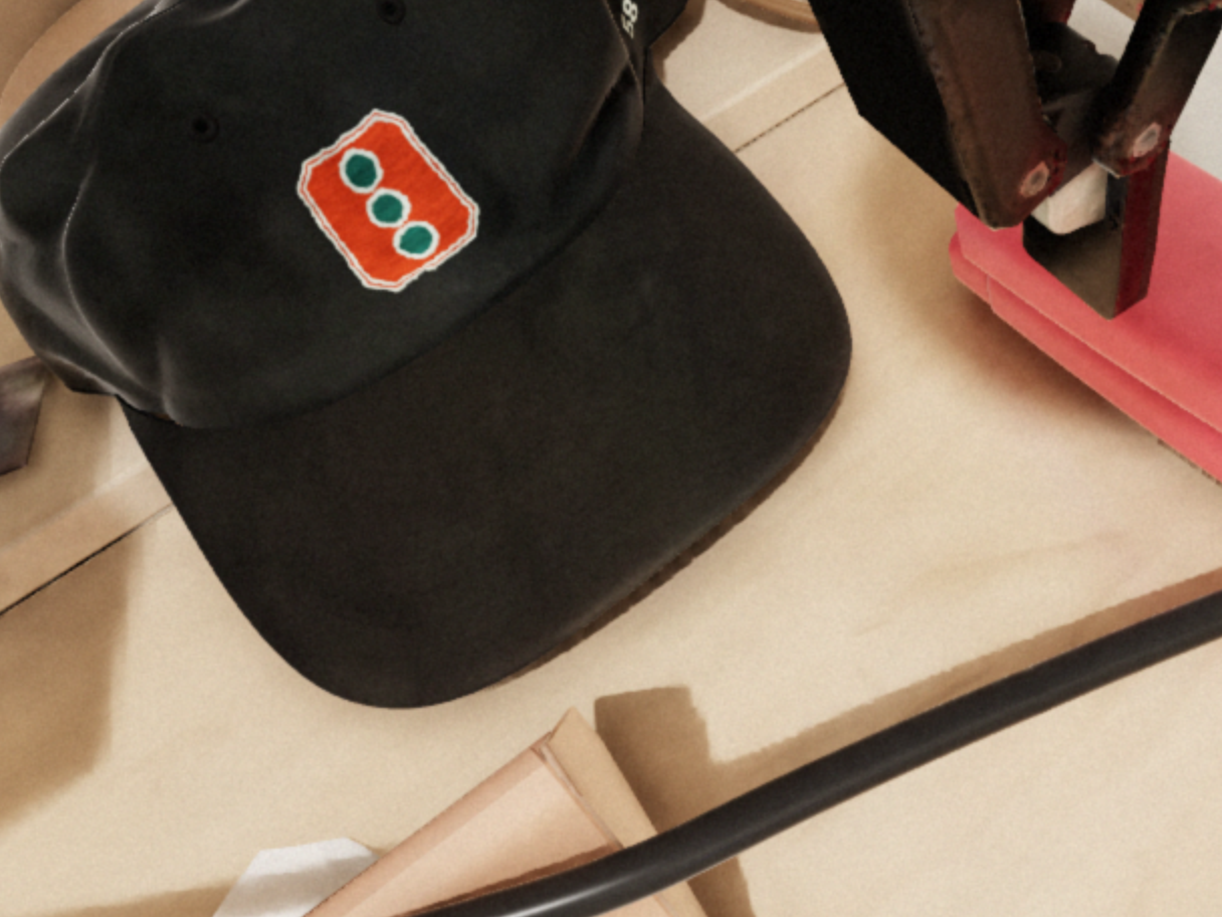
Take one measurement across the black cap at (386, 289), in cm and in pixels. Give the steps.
True span ~ 16.3 cm
Edge pixels: (155, 474), (656, 74)
Apparent span = sqrt((656 - 155)**2 + (474 - 74)**2) = 641 px
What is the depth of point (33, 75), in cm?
40.7
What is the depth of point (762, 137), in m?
0.346
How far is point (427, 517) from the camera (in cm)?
25.1
